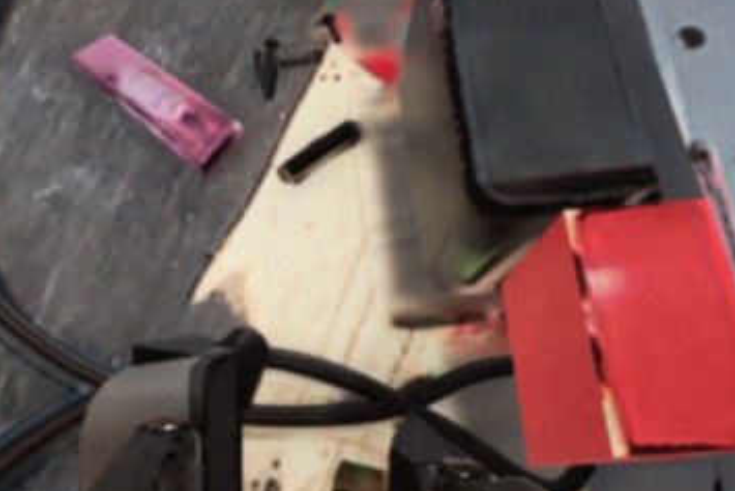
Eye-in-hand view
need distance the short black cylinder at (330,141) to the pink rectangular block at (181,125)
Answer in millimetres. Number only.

52

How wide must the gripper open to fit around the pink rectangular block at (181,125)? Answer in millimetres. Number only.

19

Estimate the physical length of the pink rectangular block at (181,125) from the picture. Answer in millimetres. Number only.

64

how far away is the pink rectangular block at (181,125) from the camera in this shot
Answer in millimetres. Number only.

228

